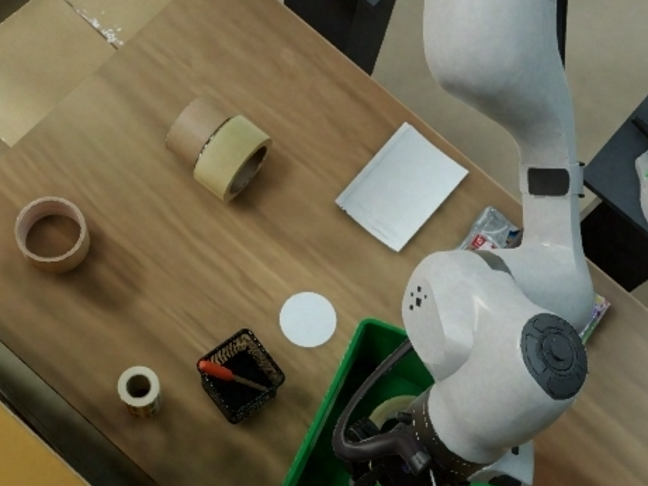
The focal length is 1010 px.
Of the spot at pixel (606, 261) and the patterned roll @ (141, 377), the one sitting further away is the spot at pixel (606, 261).
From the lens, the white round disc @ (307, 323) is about 1.29 meters away.
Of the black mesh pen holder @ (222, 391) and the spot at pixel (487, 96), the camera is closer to the spot at pixel (487, 96).
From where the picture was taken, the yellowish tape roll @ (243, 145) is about 1.25 meters away.
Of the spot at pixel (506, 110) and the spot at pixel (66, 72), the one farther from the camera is the spot at pixel (66, 72).
